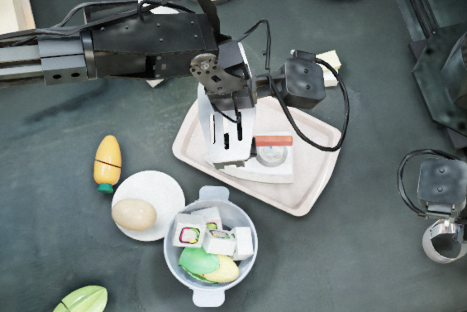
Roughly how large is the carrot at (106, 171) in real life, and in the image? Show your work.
True size ≈ 8.1 cm
Endpoints: (105, 192), (109, 135)
Size in the image = √((109 - 105)² + (192 - 135)²) = 57 px
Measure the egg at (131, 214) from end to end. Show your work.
True size ≈ 5.8 cm
Endpoints: (111, 214), (157, 214)
Size in the image = 157 - 111 = 46 px
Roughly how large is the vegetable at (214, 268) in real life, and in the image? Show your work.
True size ≈ 7.7 cm
Endpoints: (181, 255), (237, 277)
Size in the image = √((237 - 181)² + (277 - 255)²) = 60 px
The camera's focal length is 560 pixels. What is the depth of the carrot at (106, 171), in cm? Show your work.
Distance from the camera = focal length × true size / size in the image = 560 × 8.1 / 57 = 79.6 cm
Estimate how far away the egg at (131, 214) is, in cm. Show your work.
Distance from the camera = focal length × true size / size in the image = 560 × 5.8 / 46 = 70.6 cm
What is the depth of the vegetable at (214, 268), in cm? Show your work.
Distance from the camera = focal length × true size / size in the image = 560 × 7.7 / 60 = 71.9 cm
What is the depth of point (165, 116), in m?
0.827
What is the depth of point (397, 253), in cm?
78.0
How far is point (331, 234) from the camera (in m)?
0.783
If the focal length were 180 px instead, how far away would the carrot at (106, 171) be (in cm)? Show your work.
Distance from the camera = focal length × true size / size in the image = 180 × 8.1 / 57 = 25.6 cm
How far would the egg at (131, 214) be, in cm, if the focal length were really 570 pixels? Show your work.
Distance from the camera = focal length × true size / size in the image = 570 × 5.8 / 46 = 71.9 cm
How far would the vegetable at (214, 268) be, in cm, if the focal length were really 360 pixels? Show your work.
Distance from the camera = focal length × true size / size in the image = 360 × 7.7 / 60 = 46.2 cm
